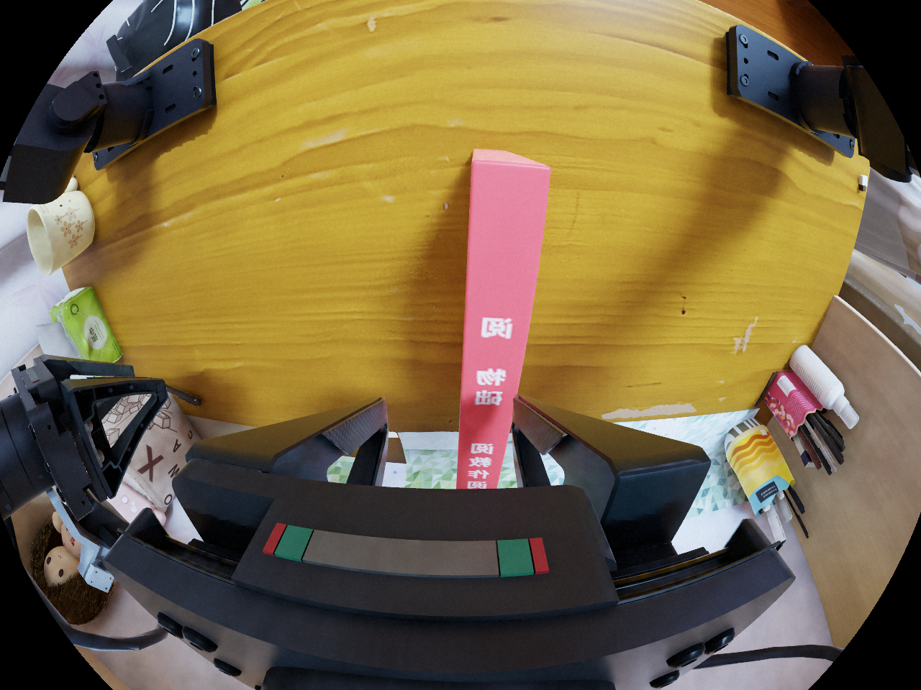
1. How far does the camera sit from the spot at pixel (570, 297) in centimetres? Number only.
28.8
2. You're trying to reach the spot at pixel (482, 103). Move left or right?
right
3. TCP to the book at pixel (490, 321), side/vertical/depth components in centimetres?
right: 1.4, up: 3.4, forward: 1.1
4. Before approaching the spot at pixel (570, 297), how far must I move horizontally and vertically to be lined up in centimetres?
right: 10.2, up: 1.0
5. Check whether the spot at pixel (629, 402) sits less than 13 centimetres away from the jaw tips. Yes or no?
No
6. Looking at this photo, what's the depth of the spot at pixel (482, 103) in centimetres? Number only.
20.1
